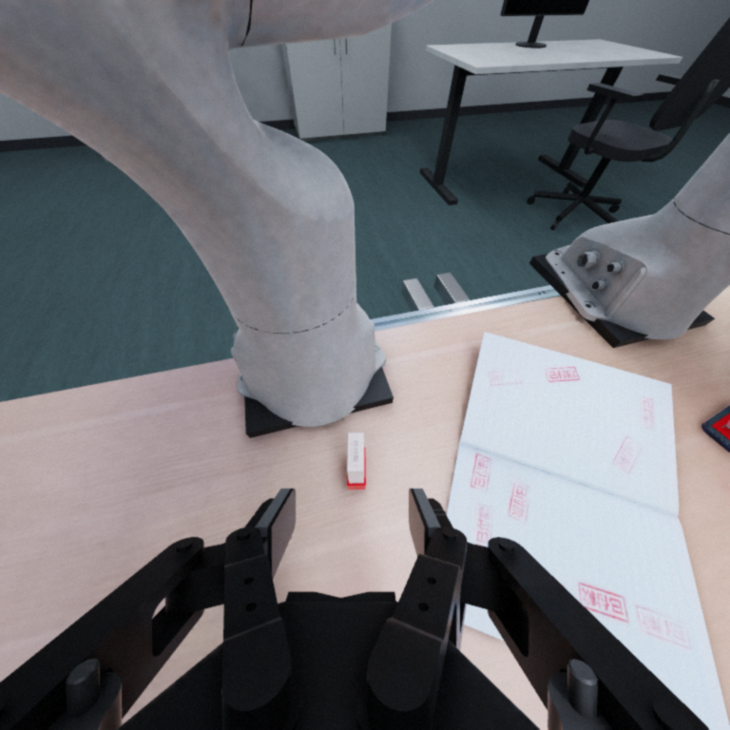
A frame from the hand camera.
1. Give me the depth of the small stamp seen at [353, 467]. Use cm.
Close to 23.8 centimetres.
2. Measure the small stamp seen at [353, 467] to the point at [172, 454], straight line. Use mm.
The distance is about 214 millimetres.
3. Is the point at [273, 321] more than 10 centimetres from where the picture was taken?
Yep.
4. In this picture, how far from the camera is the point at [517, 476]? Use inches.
Estimated at 11.6 inches.
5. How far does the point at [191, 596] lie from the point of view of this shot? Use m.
It's 0.094 metres away.
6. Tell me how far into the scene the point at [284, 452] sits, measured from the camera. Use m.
Somewhere near 0.311 metres.
